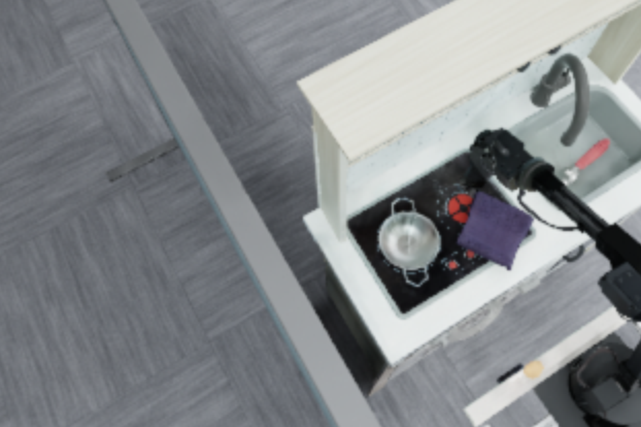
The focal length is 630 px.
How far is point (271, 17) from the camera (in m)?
2.093
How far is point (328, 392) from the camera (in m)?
0.747
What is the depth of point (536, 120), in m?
1.173
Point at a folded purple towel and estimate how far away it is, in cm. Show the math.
Position in the image: (495, 217)
Endpoints: (468, 217), (521, 242)
Apparent span = sqrt((521 - 468)^2 + (242 - 217)^2) = 59 px
Real span ≈ 9.4 cm
Depth = focal length * real span / apparent span = 630 * 9.4 / 59 = 100.4 cm
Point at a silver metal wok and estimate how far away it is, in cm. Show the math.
Position in the image: (400, 236)
Endpoints: (389, 259), (430, 221)
Apparent span = sqrt((430 - 389)^2 + (259 - 221)^2) = 56 px
Real span ≈ 9.4 cm
Depth = focal length * real span / apparent span = 630 * 9.4 / 56 = 105.8 cm
